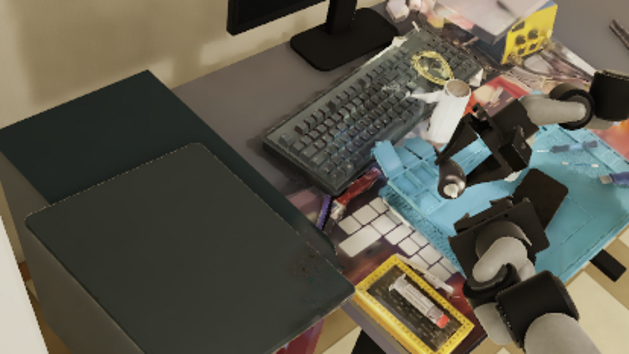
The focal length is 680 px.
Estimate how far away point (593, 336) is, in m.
1.97
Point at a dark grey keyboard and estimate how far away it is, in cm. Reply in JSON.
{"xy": [324, 151], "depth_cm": 104.3}
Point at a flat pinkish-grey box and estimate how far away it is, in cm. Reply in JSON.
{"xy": [486, 12], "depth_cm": 124.1}
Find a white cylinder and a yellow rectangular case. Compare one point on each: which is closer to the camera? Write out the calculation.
White cylinder: pixel (445, 116), depth ≈ 112.3 cm
Yellow rectangular case: pixel (383, 307), depth ≈ 90.3 cm
Depths: 90.3 < 112.3
Answer: yellow rectangular case
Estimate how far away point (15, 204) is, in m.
0.91
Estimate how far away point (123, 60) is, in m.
1.38
